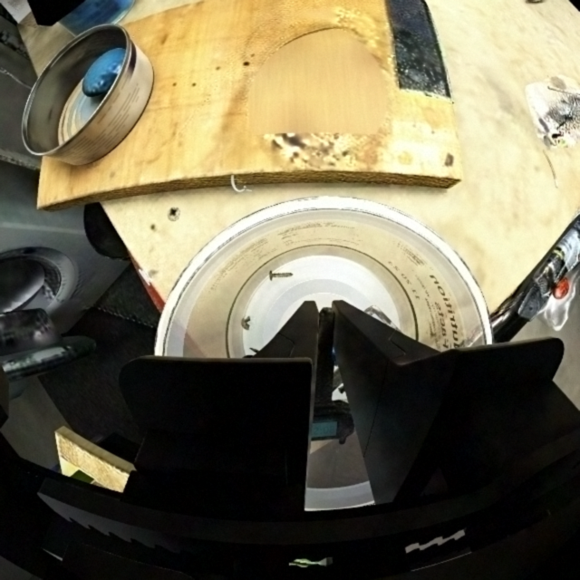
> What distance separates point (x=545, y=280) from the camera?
26.8 centimetres.
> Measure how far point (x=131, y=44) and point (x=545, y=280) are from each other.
44.7 centimetres.
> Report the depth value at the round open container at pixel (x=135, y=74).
11.0 centimetres.
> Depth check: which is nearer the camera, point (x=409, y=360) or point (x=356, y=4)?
Point (x=409, y=360).
